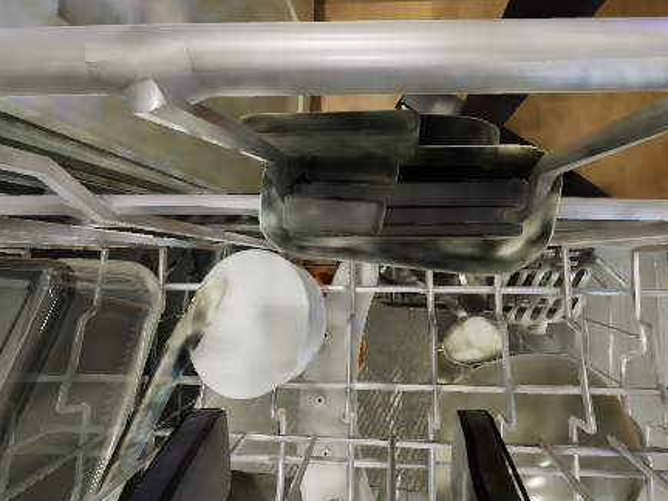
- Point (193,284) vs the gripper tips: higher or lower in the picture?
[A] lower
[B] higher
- [B]
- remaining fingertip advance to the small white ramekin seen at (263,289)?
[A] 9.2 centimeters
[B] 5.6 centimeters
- [A]
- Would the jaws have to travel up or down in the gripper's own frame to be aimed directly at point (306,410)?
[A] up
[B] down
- [B]
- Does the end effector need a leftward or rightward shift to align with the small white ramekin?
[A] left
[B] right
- [A]
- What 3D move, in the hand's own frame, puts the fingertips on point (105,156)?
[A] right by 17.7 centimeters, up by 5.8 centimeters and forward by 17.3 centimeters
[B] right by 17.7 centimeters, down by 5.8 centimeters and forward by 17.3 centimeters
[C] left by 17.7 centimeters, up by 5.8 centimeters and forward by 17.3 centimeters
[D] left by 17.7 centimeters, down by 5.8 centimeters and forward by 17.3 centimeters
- [C]
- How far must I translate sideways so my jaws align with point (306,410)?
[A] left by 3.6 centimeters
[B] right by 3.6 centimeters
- [A]
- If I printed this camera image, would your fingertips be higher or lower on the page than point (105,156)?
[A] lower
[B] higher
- [A]
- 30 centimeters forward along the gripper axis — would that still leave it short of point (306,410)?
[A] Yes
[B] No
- [B]
